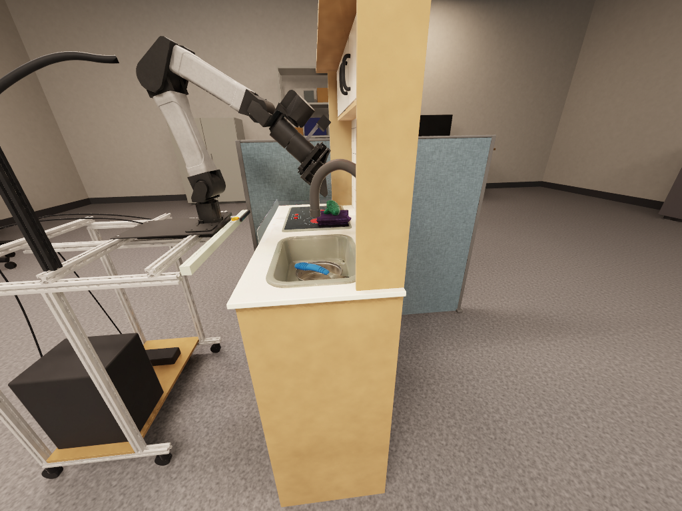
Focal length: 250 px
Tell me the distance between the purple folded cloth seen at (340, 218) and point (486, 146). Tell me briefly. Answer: About 771 millimetres, straight-line.
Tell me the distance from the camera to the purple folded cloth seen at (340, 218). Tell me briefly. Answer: 718 millimetres.
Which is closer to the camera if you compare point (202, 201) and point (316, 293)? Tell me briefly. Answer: Point (316, 293), I think.
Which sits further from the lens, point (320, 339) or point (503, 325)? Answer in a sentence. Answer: It's point (503, 325).
